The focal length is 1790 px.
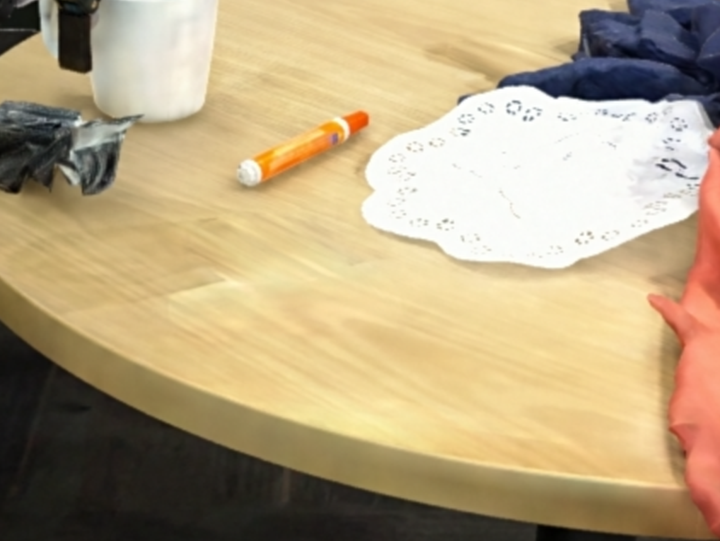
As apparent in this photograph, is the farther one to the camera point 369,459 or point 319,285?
point 319,285

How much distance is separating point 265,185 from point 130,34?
0.144 m

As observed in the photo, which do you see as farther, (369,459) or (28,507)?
(28,507)

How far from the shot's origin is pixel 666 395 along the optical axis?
0.881 meters

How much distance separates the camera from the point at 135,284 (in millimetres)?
973

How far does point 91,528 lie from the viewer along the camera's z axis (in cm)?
204.9

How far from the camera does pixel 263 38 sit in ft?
4.501

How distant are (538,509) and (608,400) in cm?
8.3

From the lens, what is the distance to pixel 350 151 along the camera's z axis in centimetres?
116.4

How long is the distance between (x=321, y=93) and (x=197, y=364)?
0.413 metres

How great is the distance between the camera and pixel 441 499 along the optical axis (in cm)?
83.0

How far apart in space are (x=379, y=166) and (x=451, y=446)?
1.104ft

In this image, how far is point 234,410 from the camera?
2.828 ft

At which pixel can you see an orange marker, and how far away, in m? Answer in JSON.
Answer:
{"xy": [290, 151], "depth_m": 1.122}

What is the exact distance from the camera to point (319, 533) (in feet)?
6.749

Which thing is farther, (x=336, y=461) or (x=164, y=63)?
(x=164, y=63)

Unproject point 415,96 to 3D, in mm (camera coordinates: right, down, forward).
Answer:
(39, -124, 1265)

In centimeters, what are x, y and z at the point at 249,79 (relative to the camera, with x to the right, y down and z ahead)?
(-7.9, -13.7, 128.4)

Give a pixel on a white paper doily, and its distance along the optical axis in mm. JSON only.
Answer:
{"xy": [548, 198], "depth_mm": 1064}
